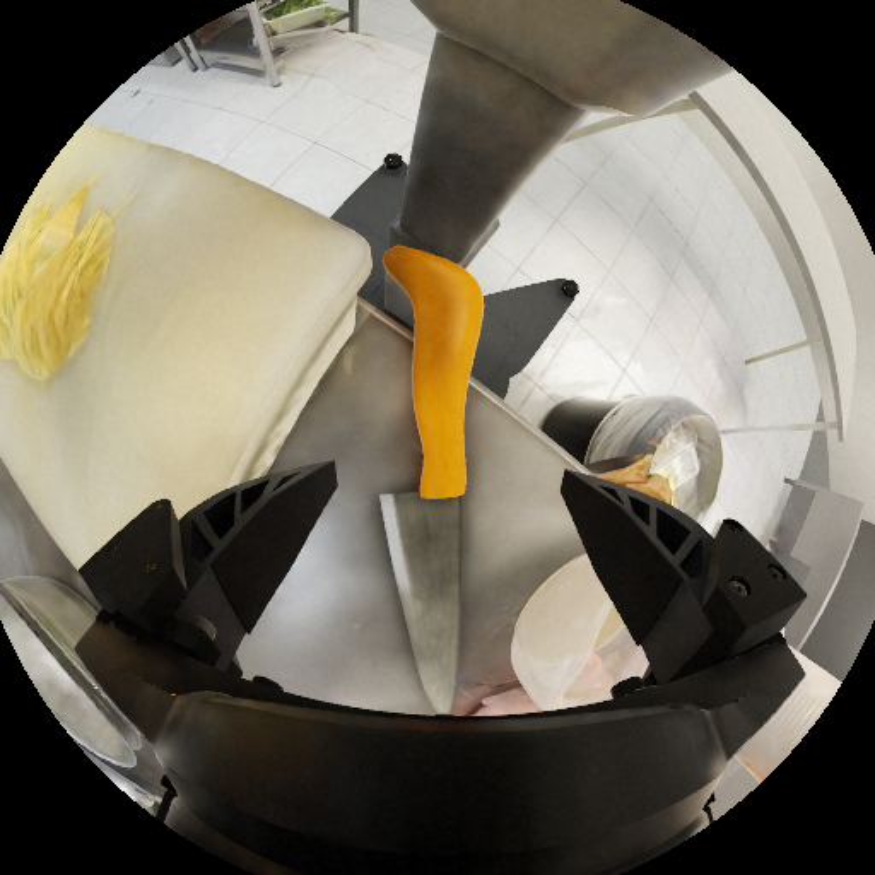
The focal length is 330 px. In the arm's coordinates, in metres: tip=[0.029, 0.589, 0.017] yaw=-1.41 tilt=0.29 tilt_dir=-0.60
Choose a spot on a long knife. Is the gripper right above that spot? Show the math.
Long knife: at (434, 573)
Spot straight below the gripper: (427, 458)
Error right in the picture ≈ 0.006 m
Error up in the picture ≈ -0.077 m
Picture right, in the arm's axes = (cos(yaw), sin(yaw)) = (cos(-1.41), sin(-1.41)) = (0.160, -0.987)
Picture up, in the arm's axes = (-sin(yaw), cos(yaw)) = (0.987, 0.160)
Move = error right × picture right + error up × picture up = 0.006 × (0.160, -0.987) + (-0.077) × (0.987, 0.160) = (-0.075, -0.018) m
New position = tip + move = (0.029, 0.589) + (-0.075, -0.018) = (-0.046, 0.571) m
Distance to move = √((-0.075)² + (-0.018)²) = 0.077 m
Lined up (within 0.02 m)? 0.077 ≥ 0.02, so no
